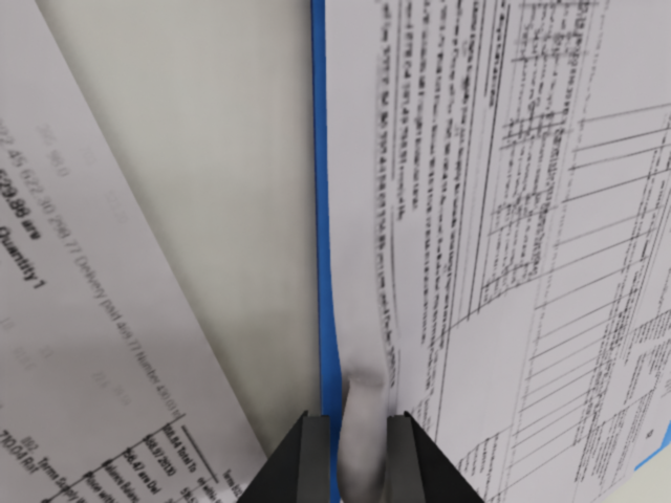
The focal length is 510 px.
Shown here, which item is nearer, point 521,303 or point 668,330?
point 521,303

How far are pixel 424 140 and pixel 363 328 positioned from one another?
4.0 centimetres

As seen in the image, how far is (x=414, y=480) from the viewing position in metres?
0.101

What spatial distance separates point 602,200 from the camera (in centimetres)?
16.1

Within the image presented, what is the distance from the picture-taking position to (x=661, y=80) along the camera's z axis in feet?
0.501

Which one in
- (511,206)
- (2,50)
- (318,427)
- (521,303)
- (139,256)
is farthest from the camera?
(521,303)

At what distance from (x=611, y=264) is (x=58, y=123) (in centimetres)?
17.5

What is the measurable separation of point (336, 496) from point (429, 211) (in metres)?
0.091

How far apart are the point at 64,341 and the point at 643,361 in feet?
0.782

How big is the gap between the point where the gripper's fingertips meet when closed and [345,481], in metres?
0.016

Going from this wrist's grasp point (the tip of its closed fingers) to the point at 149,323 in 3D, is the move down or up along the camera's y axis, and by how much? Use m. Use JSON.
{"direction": "up", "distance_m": 0.037}

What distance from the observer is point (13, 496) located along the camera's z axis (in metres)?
0.094

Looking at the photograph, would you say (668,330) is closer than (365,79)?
No

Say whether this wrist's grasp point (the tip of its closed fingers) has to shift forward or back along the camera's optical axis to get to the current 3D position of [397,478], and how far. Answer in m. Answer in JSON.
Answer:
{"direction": "back", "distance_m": 0.020}

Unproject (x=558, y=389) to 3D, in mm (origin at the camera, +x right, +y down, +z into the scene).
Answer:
(85, 53, 195)

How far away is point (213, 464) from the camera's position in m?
0.118

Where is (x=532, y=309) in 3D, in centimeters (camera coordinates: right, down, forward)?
(6.3, 1.9, 16.3)

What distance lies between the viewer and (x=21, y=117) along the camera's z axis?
0.239 feet

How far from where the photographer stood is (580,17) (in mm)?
123

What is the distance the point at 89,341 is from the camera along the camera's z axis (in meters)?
0.091

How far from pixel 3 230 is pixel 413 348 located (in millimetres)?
85

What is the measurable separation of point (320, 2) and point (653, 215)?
0.500ft

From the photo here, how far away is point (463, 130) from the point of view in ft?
0.357

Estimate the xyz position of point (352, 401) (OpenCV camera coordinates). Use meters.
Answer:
(0.004, 0.032, 0.107)

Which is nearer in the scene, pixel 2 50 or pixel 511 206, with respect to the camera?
pixel 2 50

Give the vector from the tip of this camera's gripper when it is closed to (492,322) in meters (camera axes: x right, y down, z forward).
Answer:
(0.042, -0.029, 0.030)

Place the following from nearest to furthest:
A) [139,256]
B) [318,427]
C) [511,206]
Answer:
1. [139,256]
2. [318,427]
3. [511,206]
